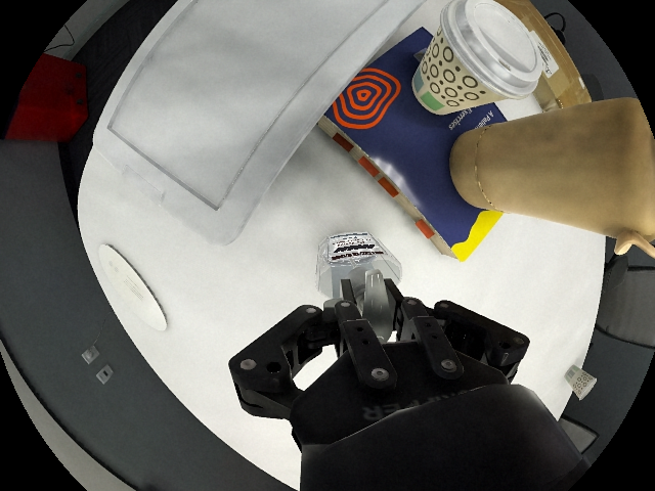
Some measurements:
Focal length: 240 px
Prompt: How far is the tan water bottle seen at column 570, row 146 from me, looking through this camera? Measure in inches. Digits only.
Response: 3.0

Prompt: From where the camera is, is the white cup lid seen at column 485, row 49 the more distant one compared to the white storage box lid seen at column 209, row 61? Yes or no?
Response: no

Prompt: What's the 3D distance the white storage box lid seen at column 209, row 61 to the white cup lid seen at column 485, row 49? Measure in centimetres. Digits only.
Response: 20.0

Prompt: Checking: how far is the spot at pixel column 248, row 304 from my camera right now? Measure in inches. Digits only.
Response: 12.3

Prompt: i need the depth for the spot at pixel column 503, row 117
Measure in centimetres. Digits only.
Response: 21.1

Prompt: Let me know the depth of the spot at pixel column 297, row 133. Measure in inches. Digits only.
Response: 5.9

